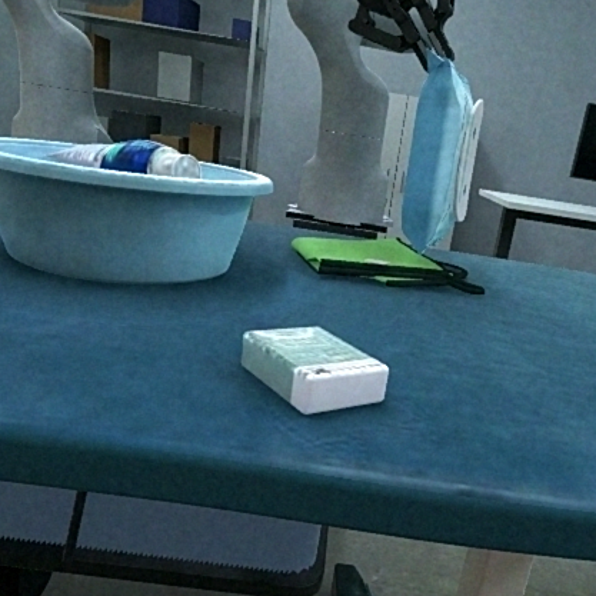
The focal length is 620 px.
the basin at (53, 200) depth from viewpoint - 17.8 in
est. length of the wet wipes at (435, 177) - 6.6 in
